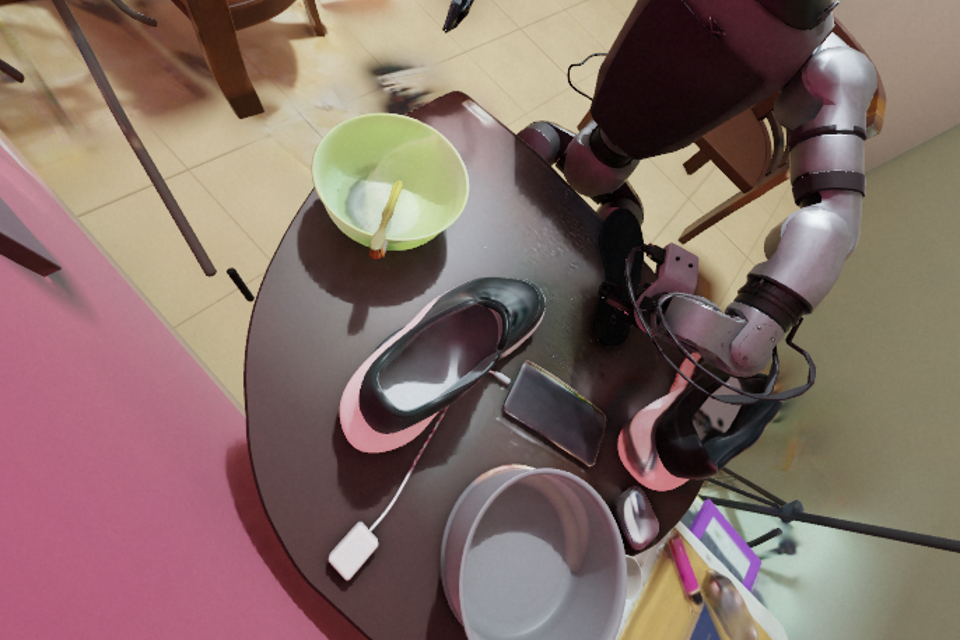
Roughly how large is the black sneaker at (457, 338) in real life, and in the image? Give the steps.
Actual size ≈ 27.3 cm
Edge pixels: (345, 438), (524, 280)
Size in pixels = √((524 − 345)² + (438 − 280)²) = 239 px
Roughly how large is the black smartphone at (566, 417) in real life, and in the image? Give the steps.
Actual size ≈ 14.3 cm
Edge pixels: (513, 383), (601, 440)
Size in pixels = √((601 − 513)² + (440 − 383)²) = 105 px
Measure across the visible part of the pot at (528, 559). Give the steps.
Actual size ≈ 18.6 cm
Edge pixels: (442, 581), (626, 581)
Size in pixels = 626 − 442 = 184 px
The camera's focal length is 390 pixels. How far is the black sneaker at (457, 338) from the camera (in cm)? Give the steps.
Depth = focal length × actual size ÷ size in pixels = 390 × 27.3 ÷ 239 = 44.5 cm
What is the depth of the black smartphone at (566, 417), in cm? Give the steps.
Depth = focal length × actual size ÷ size in pixels = 390 × 14.3 ÷ 105 = 53.1 cm
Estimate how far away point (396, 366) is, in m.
0.437
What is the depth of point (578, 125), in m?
1.811
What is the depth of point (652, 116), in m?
0.572
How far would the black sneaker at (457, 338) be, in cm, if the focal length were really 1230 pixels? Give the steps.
Depth = focal length × actual size ÷ size in pixels = 1230 × 27.3 ÷ 239 = 140.5 cm
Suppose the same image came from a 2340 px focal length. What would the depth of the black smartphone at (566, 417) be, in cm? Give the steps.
Depth = focal length × actual size ÷ size in pixels = 2340 × 14.3 ÷ 105 = 318.7 cm
